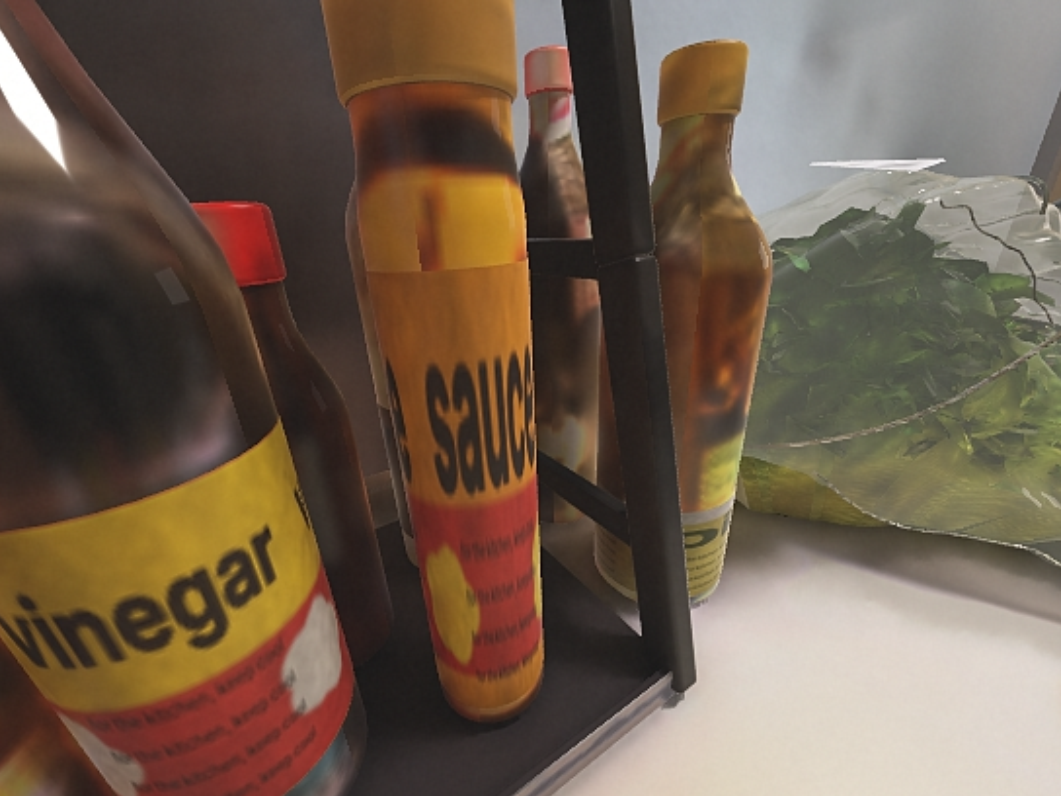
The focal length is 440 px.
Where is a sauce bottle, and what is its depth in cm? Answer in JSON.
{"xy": [437, 309], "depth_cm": 11.6}
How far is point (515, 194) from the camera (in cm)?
11.8
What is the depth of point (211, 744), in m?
0.120
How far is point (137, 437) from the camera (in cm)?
9.1
